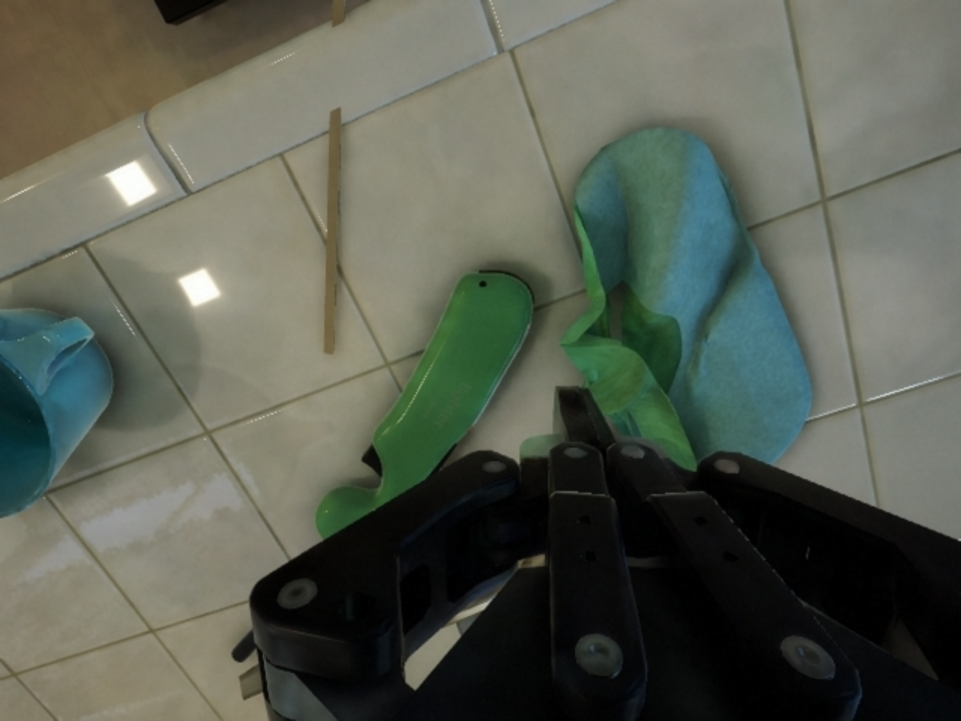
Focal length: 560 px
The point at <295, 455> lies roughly 20.0 cm from the fingertips.
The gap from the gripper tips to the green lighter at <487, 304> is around 10.2 cm.
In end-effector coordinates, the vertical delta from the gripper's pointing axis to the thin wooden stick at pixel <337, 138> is 8.1 cm up.
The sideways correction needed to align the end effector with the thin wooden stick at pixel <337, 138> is 9.2 cm left.
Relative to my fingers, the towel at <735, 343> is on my right.
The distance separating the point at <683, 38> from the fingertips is 17.8 cm.
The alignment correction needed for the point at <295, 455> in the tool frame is 13.1 cm left and 8.5 cm down.
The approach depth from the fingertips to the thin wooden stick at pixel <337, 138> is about 12.0 cm.
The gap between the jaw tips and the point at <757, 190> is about 16.5 cm.
